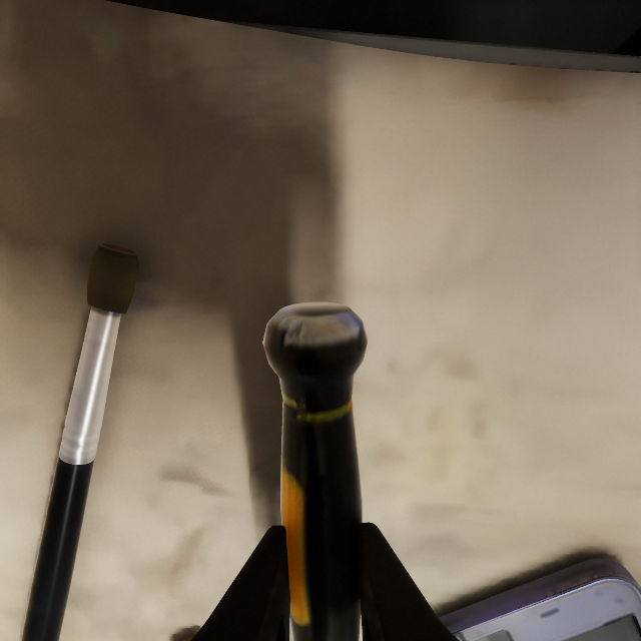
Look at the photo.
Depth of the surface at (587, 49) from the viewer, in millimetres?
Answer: 575 millimetres
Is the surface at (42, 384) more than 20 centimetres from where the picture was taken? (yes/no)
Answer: no
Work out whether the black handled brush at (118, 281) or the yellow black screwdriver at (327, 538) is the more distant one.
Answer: the black handled brush
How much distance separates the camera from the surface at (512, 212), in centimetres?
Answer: 14.2 centimetres
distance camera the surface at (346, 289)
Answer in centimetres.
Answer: 14.7 centimetres
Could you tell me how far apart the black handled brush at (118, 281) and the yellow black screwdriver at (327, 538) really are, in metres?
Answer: 0.084 metres
